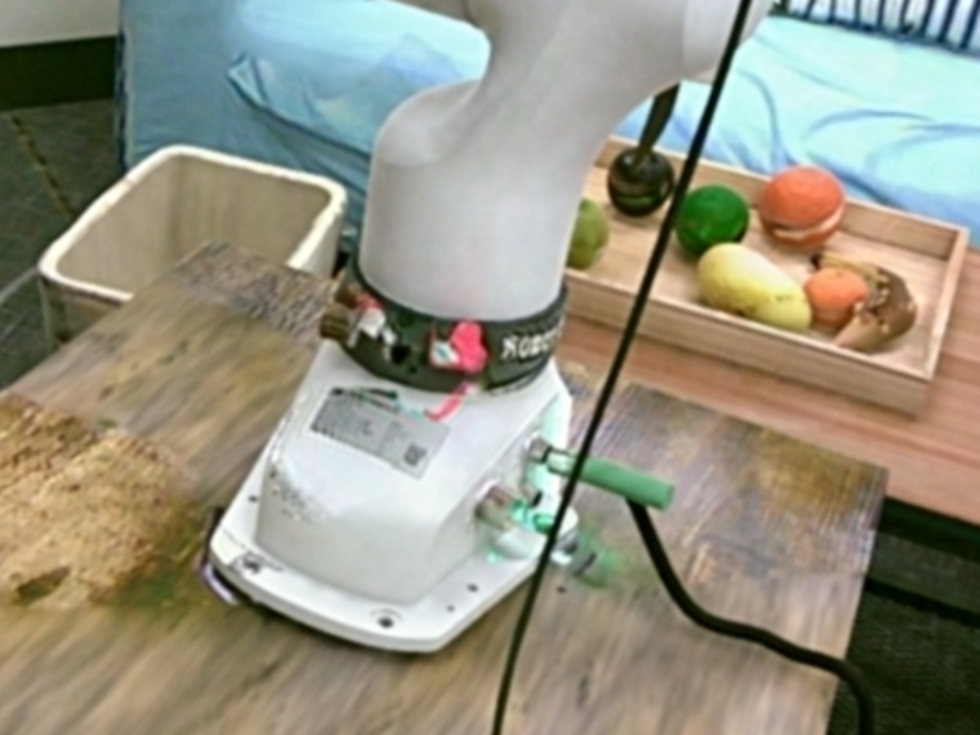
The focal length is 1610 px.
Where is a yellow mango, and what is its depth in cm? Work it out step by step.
Pixel: (760, 289)
Edges: (699, 268), (808, 304)
Span in pixels = √((808 - 699)² + (304 - 268)²) = 115 px
Physical span ≈ 9.6 cm
Depth = focal length × physical span / span in pixels = 1610 × 9.6 / 115 = 134.4 cm
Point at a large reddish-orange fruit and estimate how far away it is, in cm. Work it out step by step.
Pixel: (819, 195)
Edges: (757, 207), (845, 207)
Span in pixels = 845 - 757 = 88 px
Physical span ≈ 7.5 cm
Depth = focal length × physical span / span in pixels = 1610 × 7.5 / 88 = 137.2 cm
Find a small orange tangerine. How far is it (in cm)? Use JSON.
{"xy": [824, 289], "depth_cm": 132.7}
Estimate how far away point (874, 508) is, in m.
0.985
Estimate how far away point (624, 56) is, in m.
0.730
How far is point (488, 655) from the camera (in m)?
0.835
